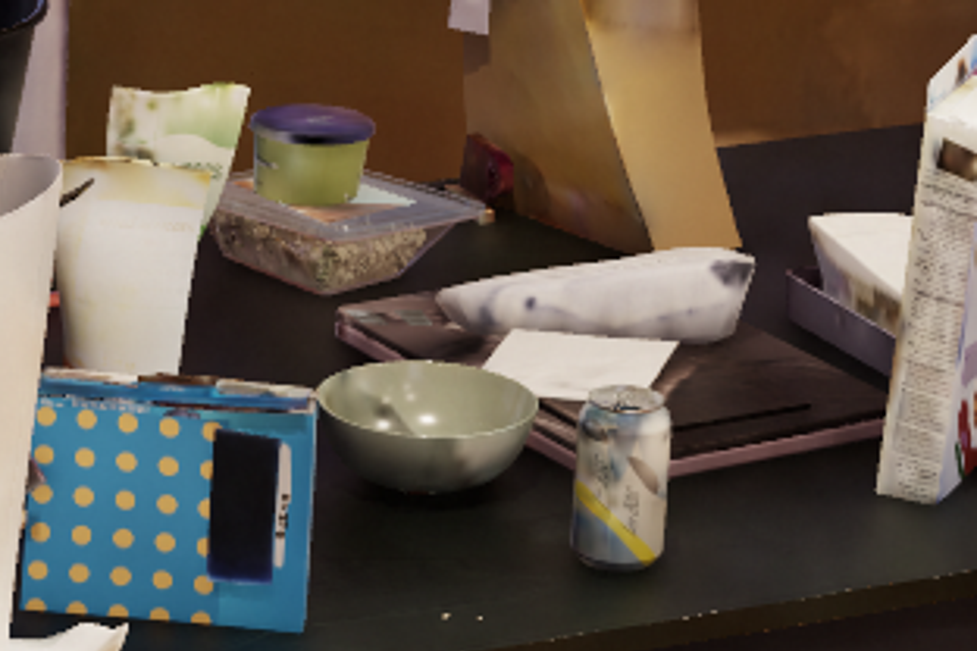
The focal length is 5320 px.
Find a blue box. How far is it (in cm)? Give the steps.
Position in the image: (164, 539)
Endpoints: (161, 619), (180, 376)
Span in the image = sqrt((180 - 161)^2 + (619 - 376)^2) = 244 px
True span ≈ 16.9 cm
Depth = focal length * true span / span in the image = 5320 * 16.9 / 244 = 368.5 cm
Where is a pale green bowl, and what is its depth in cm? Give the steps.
Position in the image: (367, 408)
Endpoints: (323, 427), (531, 427)
Span in the image = 531 - 323 = 208 px
True span ≈ 15.2 cm
Depth = focal length * true span / span in the image = 5320 * 15.2 / 208 = 388.8 cm
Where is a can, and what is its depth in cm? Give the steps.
Position in the image: (615, 505)
Endpoints: (615, 572), (626, 385)
Span in the image = sqrt((626 - 615)^2 + (572 - 385)^2) = 187 px
True span ≈ 13.3 cm
Depth = focal length * true span / span in the image = 5320 * 13.3 / 187 = 378.4 cm
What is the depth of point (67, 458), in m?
3.65
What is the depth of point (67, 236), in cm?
405.7
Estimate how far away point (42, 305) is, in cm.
346.9
